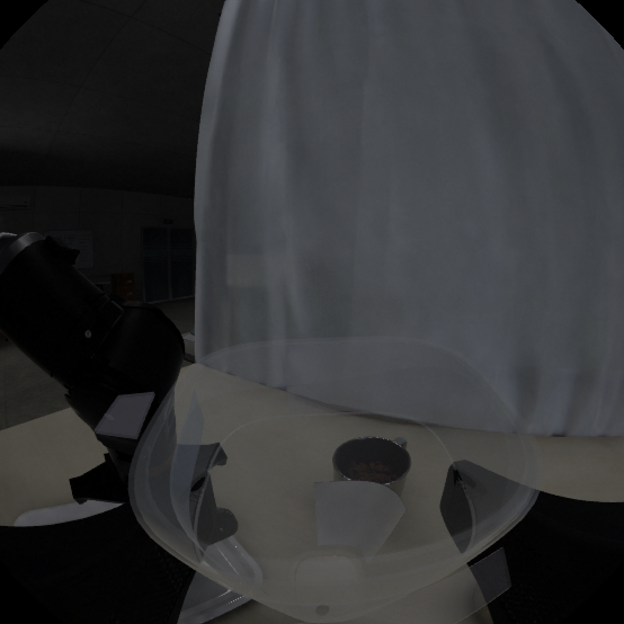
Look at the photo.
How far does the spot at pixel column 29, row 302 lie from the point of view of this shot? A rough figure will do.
8 cm.
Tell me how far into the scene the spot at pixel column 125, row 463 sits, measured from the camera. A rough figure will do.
13 cm.
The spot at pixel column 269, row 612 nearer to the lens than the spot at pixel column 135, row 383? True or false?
False.
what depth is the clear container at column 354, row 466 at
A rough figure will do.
11 cm.
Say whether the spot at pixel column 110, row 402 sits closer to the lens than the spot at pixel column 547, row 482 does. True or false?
True.
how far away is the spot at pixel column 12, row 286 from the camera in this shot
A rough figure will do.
7 cm.
